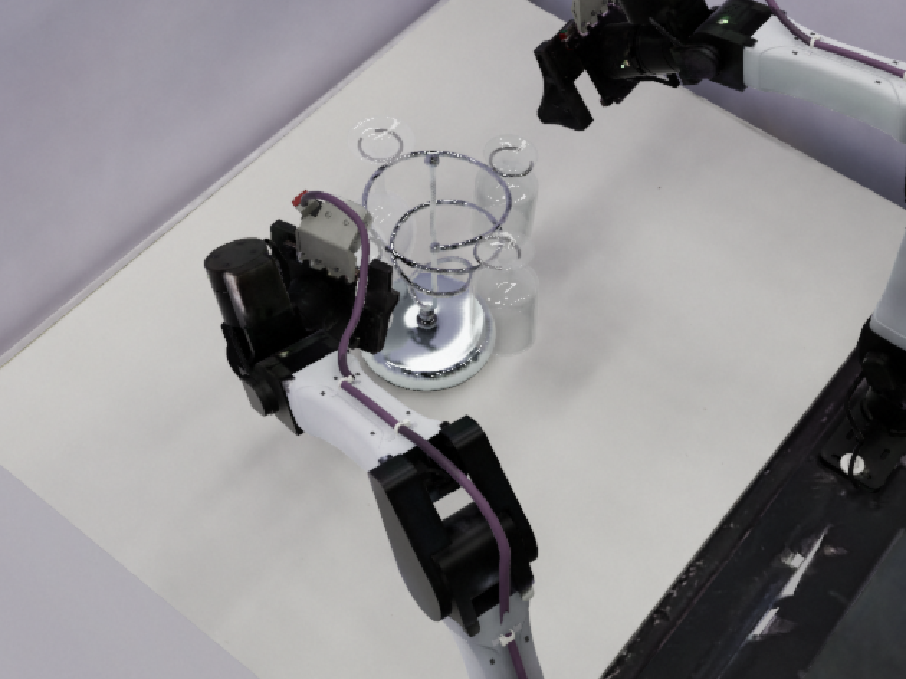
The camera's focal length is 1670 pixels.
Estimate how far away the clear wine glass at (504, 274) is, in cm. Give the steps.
Physical size ≈ 12.8 cm
Edge pixels: (504, 230), (504, 356)
Size in pixels = 356 - 230 = 126 px
Depth = focal length * physical size / size in pixels = 1670 * 12.8 / 126 = 169.7 cm
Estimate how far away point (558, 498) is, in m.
1.717
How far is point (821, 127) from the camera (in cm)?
207.6
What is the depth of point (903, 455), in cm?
176.1
